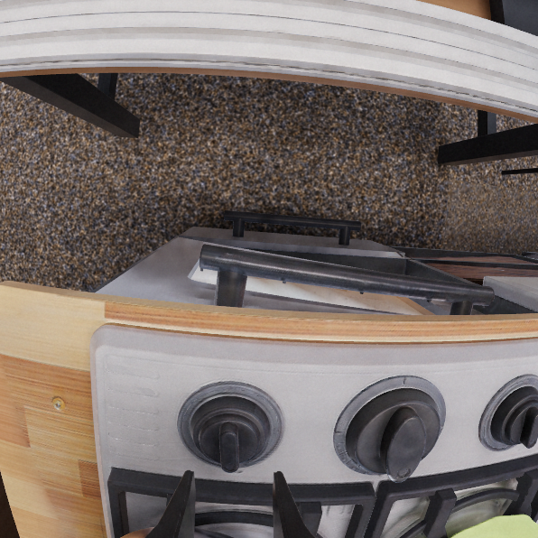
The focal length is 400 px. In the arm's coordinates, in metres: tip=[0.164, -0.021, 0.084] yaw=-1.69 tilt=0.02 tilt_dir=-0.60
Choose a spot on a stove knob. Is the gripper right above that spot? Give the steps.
Stove knob: pixel (242, 423)
Where the gripper would land: (234, 444)
Gap right in the picture ~ 0.003 m
Gap up in the picture ~ 0.006 m
Picture right, in the arm's axes = (cos(yaw), sin(yaw)) = (cos(-1.69), sin(-1.69)) = (-0.119, -0.993)
Picture up, in the arm's axes = (-sin(yaw), cos(yaw)) = (0.993, -0.119)
Move = gap right * picture right + gap up * picture up = 0.003 * (-0.119, -0.993) + 0.006 * (0.993, -0.119) = (0.006, -0.004) m
New position = tip + move = (0.164, -0.021) + (0.006, -0.004) = (0.170, -0.025) m
Length of the move = sqrt(0.006**2 + (-0.004)**2) = 0.007 m
Lined up (within 0.02 m)? 0.007 < 0.02, so yes
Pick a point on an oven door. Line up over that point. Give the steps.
Oven door: pixel (233, 240)
Where the gripper would land: (234, 444)
Gap right in the picture ~ -0.008 m
Gap up in the picture ~ 0.041 m
Picture right, in the arm's axes = (cos(yaw), sin(yaw)) = (cos(-1.69), sin(-1.69)) = (-0.119, -0.993)
Picture up, in the arm's axes = (-sin(yaw), cos(yaw)) = (0.993, -0.119)
Move = gap right * picture right + gap up * picture up = -0.008 * (-0.119, -0.993) + 0.041 * (0.993, -0.119) = (0.042, 0.003) m
New position = tip + move = (0.164, -0.021) + (0.042, 0.003) = (0.206, -0.018) m
Length of the move = sqrt(0.042**2 + 0.003**2) = 0.042 m
Lined up before moving (within 0.02 m)? 0.042 >= 0.02, so no
